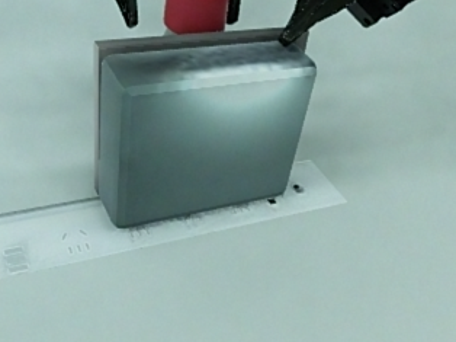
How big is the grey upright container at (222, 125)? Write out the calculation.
True size ≈ 15.7 cm
Opposite edges: (100, 142), (303, 126)
Size in the image = √((303 - 100)² + (142 - 126)²) = 204 px
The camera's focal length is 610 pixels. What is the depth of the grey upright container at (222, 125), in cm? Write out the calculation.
Distance = focal length × true size / size in the image = 610 × 15.7 / 204 = 46.9 cm
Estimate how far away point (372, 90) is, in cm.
71.2
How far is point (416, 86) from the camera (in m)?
0.738
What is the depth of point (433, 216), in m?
0.545
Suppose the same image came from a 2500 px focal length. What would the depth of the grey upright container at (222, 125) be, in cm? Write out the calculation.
Distance = focal length × true size / size in the image = 2500 × 15.7 / 204 = 192.4 cm
